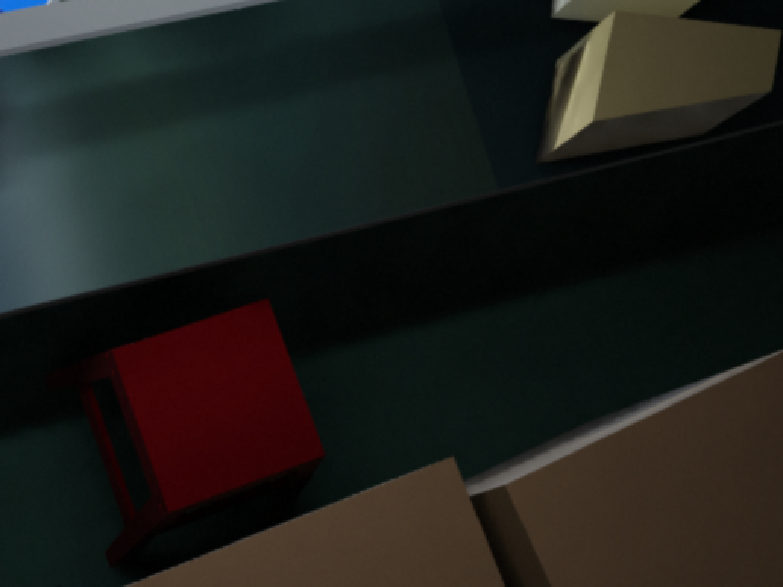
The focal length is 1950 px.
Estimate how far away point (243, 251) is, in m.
3.06
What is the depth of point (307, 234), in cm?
309.8
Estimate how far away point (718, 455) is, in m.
3.05
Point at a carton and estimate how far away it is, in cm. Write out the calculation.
Position in the image: (610, 87)
Edge pixels: (551, 91), (778, 51)
Size in the image = √((778 − 551)² + (91 − 51)²) = 230 px
Actual size ≈ 37.8 cm
Distance = focal length × actual size / size in the image = 1950 × 37.8 / 230 = 320.5 cm
